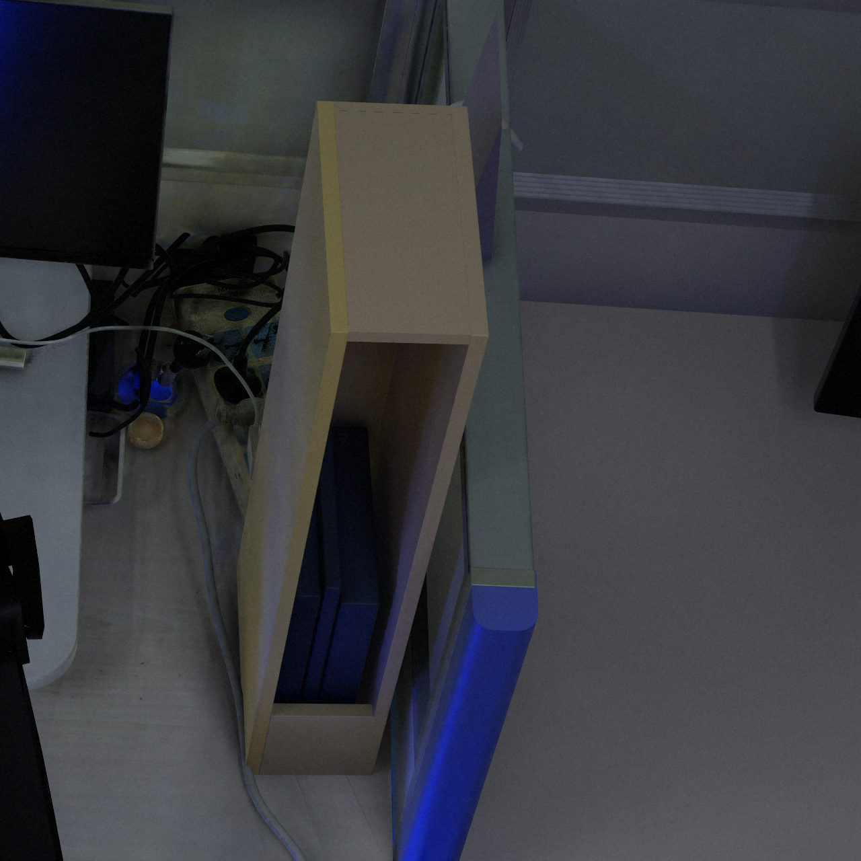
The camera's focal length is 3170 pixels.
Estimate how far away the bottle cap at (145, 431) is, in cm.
281.8
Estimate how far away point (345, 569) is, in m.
2.42
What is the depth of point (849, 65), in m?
2.65
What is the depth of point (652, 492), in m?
2.78
